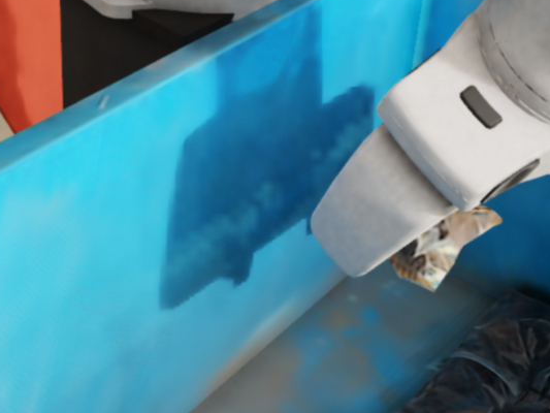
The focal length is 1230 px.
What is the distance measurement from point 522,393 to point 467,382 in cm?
3.5

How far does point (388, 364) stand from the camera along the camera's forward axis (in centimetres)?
79.7

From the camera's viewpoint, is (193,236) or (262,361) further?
(262,361)

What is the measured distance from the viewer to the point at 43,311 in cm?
58.6

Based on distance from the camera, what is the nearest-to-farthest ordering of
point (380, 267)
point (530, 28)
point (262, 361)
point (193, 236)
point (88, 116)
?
point (530, 28), point (88, 116), point (193, 236), point (262, 361), point (380, 267)

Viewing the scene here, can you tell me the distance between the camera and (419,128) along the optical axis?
53.4 centimetres

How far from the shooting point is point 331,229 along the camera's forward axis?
583 millimetres

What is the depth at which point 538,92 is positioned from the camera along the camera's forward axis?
1.757 feet

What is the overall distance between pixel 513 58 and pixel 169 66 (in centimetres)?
17.3

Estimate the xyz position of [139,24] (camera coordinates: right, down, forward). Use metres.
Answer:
(-0.086, -0.117, 0.795)

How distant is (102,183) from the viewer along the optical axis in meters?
0.583

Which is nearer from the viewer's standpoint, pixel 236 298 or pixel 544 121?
pixel 544 121

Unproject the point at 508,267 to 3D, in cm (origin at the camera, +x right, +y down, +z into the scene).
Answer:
(16.0, 4.2, 83.6)

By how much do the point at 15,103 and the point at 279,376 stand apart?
505mm

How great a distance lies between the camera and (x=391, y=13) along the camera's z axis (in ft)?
2.495

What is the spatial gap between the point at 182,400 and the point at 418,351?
0.554 ft

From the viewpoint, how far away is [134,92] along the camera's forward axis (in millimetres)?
588
